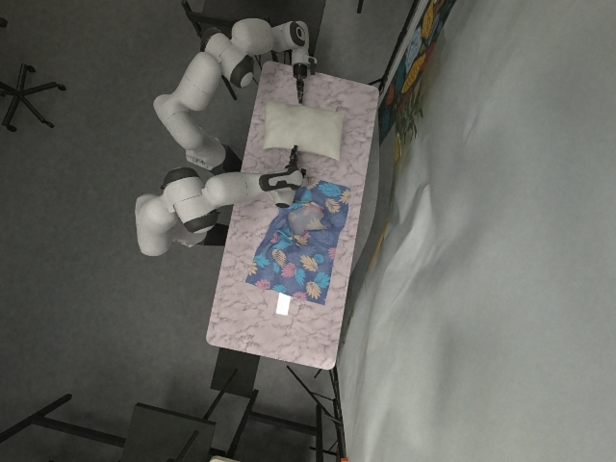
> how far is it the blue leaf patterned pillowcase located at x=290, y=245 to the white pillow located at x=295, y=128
0.6 m
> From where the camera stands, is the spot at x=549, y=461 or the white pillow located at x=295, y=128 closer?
The spot at x=549, y=461
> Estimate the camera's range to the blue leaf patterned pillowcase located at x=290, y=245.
1.3 m
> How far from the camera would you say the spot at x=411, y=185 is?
1.1 m
